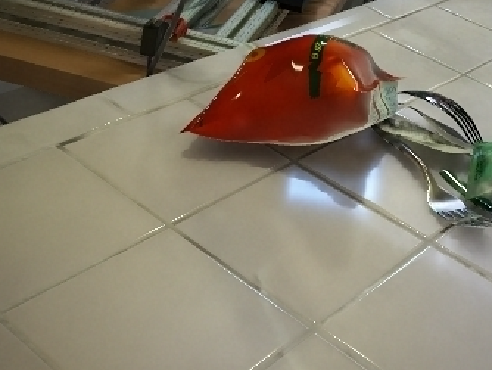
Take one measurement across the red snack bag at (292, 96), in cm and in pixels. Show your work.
Physical size ≈ 7.0 cm
Edge pixels: (289, 144), (297, 37)
Size in the image = √((297 - 289)² + (144 - 37)²) = 107 px
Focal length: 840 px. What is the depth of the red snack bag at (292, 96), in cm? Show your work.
Depth = focal length × physical size / size in the image = 840 × 7.0 / 107 = 55.0 cm
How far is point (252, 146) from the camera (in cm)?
57.5
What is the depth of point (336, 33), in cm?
75.9
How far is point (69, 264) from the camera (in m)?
0.45
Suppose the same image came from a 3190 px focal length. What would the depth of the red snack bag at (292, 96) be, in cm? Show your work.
Depth = focal length × physical size / size in the image = 3190 × 7.0 / 107 = 208.7 cm
